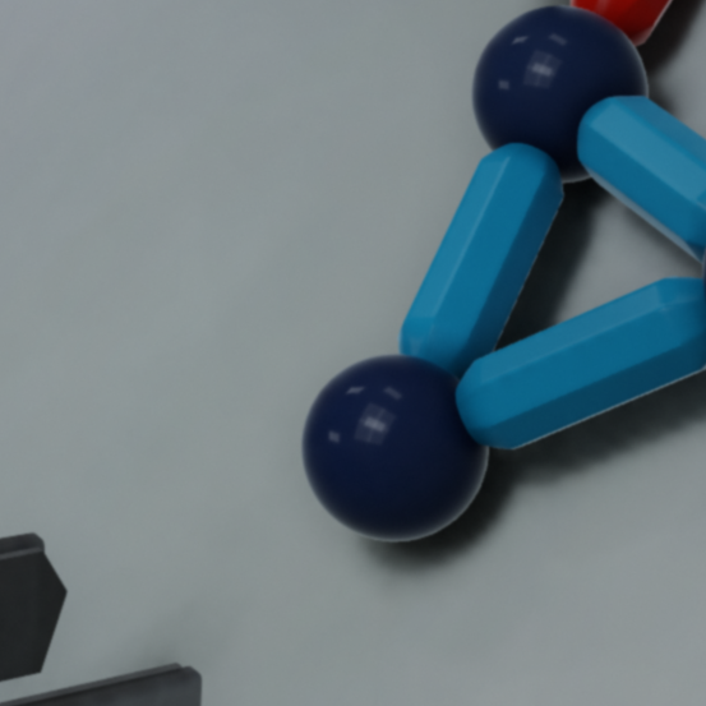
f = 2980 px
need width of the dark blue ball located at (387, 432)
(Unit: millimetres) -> 30
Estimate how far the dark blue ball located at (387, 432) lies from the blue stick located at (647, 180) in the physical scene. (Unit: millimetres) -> 65
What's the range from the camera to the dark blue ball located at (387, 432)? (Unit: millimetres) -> 523
